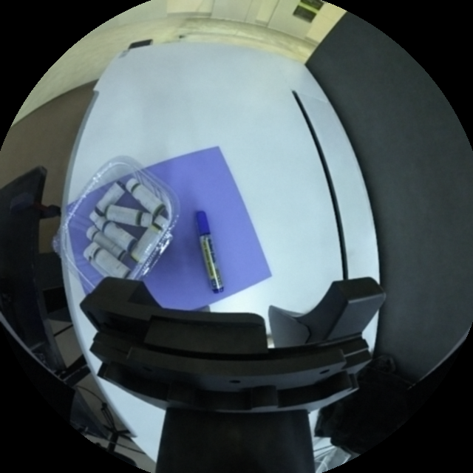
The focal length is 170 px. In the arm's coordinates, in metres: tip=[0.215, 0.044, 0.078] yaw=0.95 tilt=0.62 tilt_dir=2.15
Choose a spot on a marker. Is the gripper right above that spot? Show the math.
Marker: pixel (216, 271)
Going straight down, the gripper lands at: (221, 289)
Error right in the picture ≈ -0.009 m
Error up in the picture ≈ 0.028 m
Picture right, in the arm's axes = (cos(yaw), sin(yaw)) = (cos(0.95), sin(0.95)) = (0.582, 0.813)
Picture up, in the arm's axes = (-sin(yaw), cos(yaw)) = (-0.813, 0.582)
Move = error right × picture right + error up × picture up = -0.009 × (0.582, 0.813) + 0.028 × (-0.813, 0.582) = (-0.028, 0.009) m
Target = tip + move = (0.215, 0.044) + (-0.028, 0.009) = (0.187, 0.053) m
Distance to move = √((-0.028)² + 0.009²) = 0.029 m
Lined up (within 0.02 m)? 0.029 ≥ 0.02, so no
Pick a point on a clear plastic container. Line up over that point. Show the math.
Clear plastic container: pixel (104, 225)
Going straight down, the gripper lands at: (221, 289)
Error right in the picture ≈ -0.165 m
Error up in the picture ≈ 0.084 m
Picture right, in the arm's axes = (cos(yaw), sin(yaw)) = (cos(0.95), sin(0.95)) = (0.582, 0.813)
Picture up, in the arm's axes = (-sin(yaw), cos(yaw)) = (-0.813, 0.582)
Move = error right × picture right + error up × picture up = -0.165 × (0.582, 0.813) + 0.084 × (-0.813, 0.582) = (-0.164, -0.085) m
Target = tip + move = (0.215, 0.044) + (-0.164, -0.085) = (0.051, -0.041) m
Distance to move = √((-0.164)² + (-0.085)²) = 0.185 m
Already lined up (within 0.02 m)? 0.185 ≥ 0.02, so no
